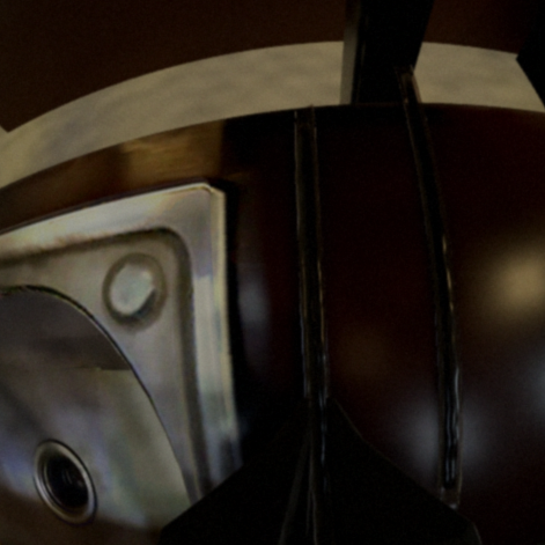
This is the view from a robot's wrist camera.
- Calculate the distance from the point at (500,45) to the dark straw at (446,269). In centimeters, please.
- 178.3 centimeters
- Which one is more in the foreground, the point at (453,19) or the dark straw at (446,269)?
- the dark straw at (446,269)
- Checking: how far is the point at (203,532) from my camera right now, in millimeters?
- 40 millimeters
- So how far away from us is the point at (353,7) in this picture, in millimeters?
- 353 millimeters
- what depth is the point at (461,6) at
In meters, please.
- 0.915 meters
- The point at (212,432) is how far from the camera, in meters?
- 0.116 meters
